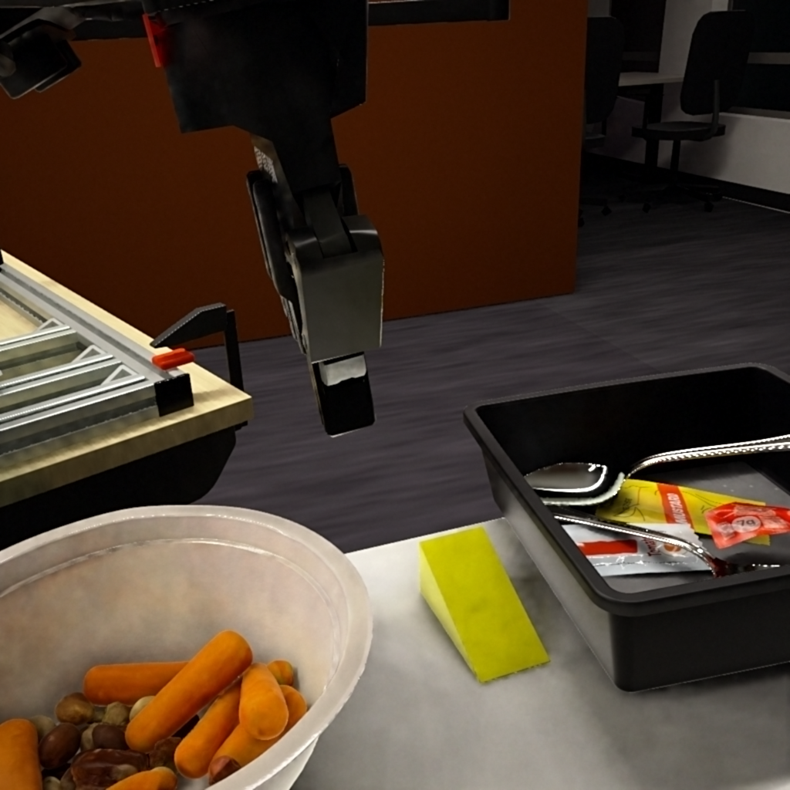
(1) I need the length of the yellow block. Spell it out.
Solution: Sixty-four millimetres
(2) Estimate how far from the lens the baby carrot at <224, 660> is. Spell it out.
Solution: Two hundred ninety millimetres
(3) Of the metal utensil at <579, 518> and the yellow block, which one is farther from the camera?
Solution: The metal utensil
